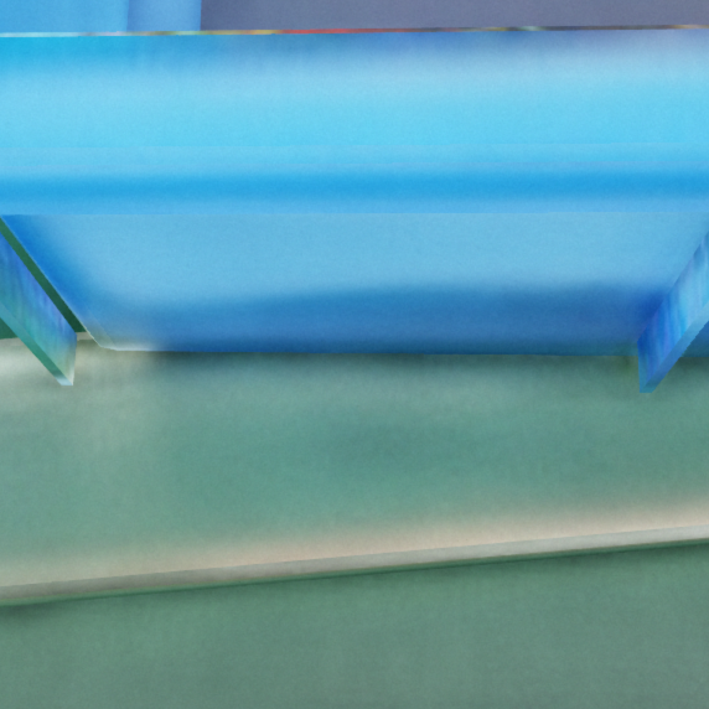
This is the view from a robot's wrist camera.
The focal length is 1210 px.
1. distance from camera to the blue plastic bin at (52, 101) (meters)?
0.119
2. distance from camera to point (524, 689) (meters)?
0.212
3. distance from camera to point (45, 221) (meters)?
0.161
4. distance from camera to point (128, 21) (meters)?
0.238
